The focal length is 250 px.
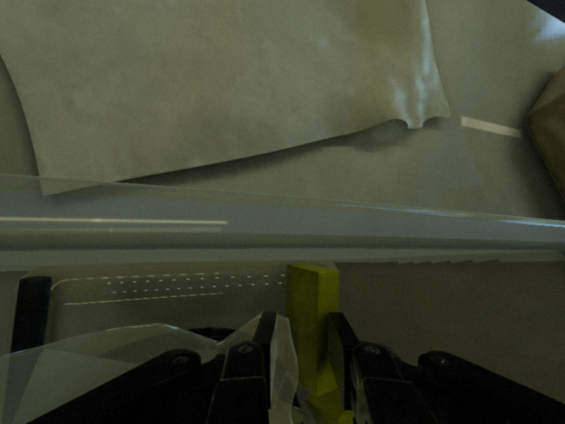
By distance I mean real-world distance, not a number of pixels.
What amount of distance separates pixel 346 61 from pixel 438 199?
0.434 ft

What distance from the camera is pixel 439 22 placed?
0.216 m

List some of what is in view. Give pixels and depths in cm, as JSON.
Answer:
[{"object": "black rod", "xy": [36, 293], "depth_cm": 10.4}]

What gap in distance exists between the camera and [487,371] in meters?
0.066

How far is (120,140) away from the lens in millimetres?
122

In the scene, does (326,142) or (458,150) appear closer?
(326,142)

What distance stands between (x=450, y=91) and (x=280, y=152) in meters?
0.176

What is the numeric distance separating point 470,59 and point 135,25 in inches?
10.82

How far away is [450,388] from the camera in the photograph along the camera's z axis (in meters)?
0.065

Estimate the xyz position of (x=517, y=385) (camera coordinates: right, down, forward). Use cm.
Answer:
(5.8, 4.3, 6.0)

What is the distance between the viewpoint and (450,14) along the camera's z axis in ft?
0.728

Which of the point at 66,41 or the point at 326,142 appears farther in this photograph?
the point at 326,142

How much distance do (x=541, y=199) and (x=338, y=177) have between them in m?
0.260

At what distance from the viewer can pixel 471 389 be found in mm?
61

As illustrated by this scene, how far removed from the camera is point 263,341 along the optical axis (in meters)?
0.091

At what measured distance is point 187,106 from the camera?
0.132m

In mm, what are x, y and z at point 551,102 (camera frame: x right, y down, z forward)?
(258, -105, 230)

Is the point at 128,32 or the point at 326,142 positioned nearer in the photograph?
the point at 128,32
